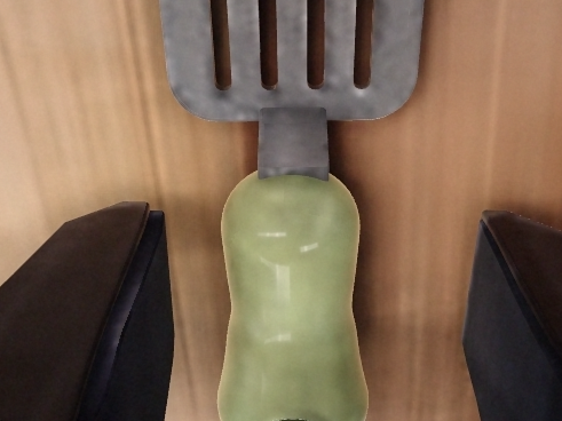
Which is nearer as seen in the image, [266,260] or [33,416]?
[33,416]

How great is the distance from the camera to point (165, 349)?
0.091 metres

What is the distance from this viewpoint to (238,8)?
0.286 feet

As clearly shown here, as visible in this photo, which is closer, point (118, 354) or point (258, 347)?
point (118, 354)

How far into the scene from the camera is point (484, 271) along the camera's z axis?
8.9 centimetres

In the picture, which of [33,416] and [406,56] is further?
[406,56]

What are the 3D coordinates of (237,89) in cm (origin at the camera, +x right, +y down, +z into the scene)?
(-0.6, -1.6, 9.3)

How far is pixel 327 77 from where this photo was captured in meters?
0.092

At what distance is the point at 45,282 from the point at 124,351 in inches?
0.53

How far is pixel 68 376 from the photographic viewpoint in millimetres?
63

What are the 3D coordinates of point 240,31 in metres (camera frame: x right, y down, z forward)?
(-0.005, -0.023, 0.089)

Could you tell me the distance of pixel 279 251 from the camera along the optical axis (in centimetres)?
8.5

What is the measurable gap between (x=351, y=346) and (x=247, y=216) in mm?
26

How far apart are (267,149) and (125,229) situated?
0.021 metres

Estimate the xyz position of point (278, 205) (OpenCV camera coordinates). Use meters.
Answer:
(0.000, -0.001, 0.085)

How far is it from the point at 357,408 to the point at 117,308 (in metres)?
0.044

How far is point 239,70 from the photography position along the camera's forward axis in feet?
0.300

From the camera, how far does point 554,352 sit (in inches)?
2.60

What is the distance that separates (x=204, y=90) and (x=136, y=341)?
3.6 centimetres

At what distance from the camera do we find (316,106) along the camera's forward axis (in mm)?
94
